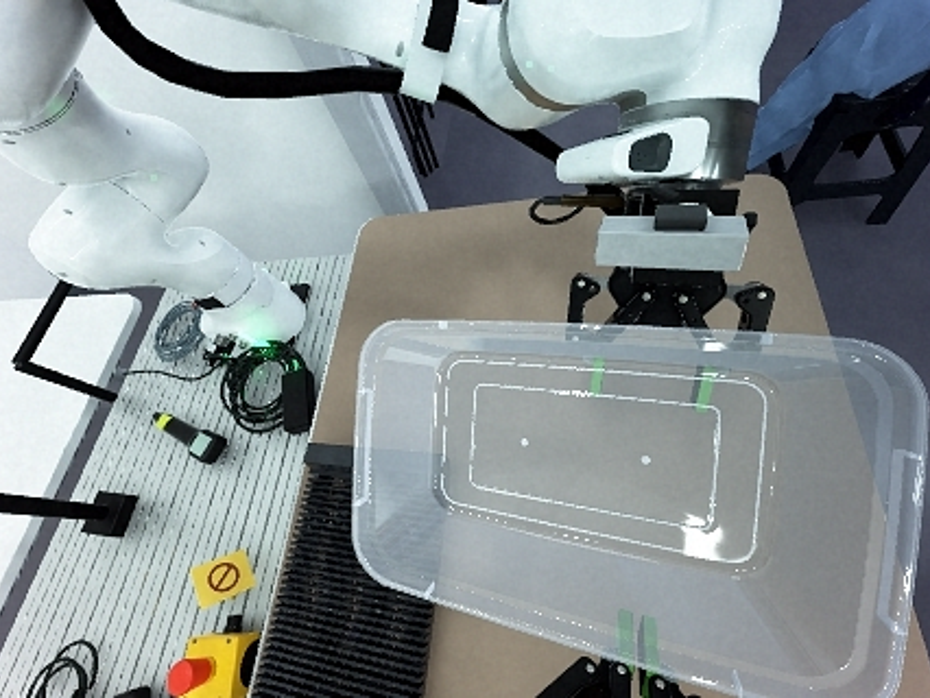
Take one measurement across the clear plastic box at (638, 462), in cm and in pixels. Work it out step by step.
Real size ≈ 21.3 cm
Endpoints: (626, 664), (647, 327)
Apparent size = √((647 − 626)² + (664 − 327)²) = 338 px
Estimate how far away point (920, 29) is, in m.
0.908
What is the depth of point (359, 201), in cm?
160.5
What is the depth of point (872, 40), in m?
0.998
